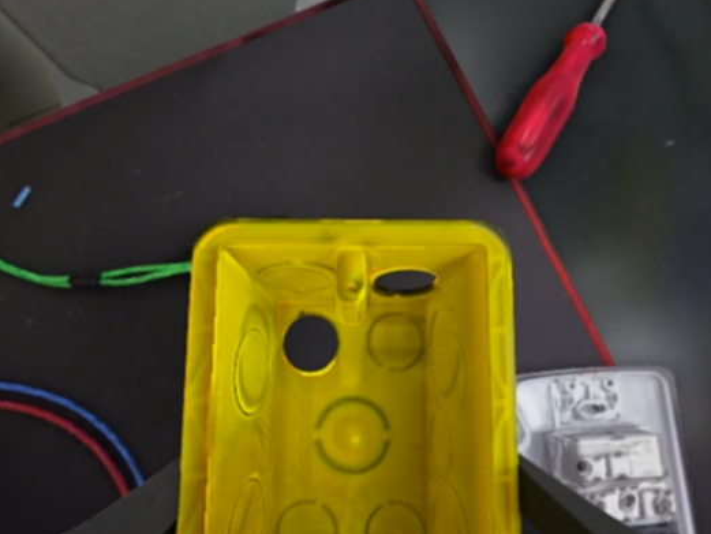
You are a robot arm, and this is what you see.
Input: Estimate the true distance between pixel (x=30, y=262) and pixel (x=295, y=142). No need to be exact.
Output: 6 in.
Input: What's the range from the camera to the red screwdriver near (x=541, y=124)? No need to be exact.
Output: 9 in.
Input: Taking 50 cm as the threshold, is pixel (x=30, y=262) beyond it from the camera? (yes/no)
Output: No.
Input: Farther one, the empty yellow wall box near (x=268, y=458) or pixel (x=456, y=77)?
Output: Pixel (x=456, y=77).
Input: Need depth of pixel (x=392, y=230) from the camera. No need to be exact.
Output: 4 in.
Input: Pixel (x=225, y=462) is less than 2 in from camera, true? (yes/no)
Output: No.
